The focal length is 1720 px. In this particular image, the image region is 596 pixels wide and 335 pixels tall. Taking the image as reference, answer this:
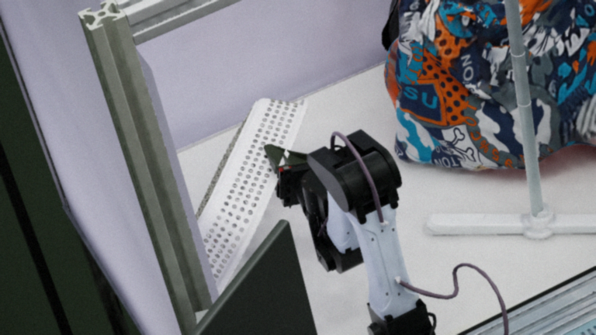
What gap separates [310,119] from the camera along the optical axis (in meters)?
3.190

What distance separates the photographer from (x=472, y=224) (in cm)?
285.8

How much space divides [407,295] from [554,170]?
1.797 ft

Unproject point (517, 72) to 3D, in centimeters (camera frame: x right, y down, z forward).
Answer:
(33.8, -14.6, 265.5)

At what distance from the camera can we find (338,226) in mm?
2586

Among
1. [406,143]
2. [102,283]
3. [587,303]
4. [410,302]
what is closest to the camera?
[410,302]

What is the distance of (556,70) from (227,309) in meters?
1.194

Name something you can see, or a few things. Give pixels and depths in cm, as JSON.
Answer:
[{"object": "white plastic basket", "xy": [233, 250], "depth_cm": 272.1}]

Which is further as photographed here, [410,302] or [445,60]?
[445,60]

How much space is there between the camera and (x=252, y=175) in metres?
2.771

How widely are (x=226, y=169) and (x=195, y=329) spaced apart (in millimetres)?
1076

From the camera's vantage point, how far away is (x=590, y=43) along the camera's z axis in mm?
2786

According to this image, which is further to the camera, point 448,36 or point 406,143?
point 406,143

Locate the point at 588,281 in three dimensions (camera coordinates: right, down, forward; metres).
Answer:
(0.463, 0.181, 2.744)

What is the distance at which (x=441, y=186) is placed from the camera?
2980mm

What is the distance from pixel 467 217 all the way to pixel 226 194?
0.421 metres

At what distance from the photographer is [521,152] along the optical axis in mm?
2884

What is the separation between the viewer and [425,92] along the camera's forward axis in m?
2.865
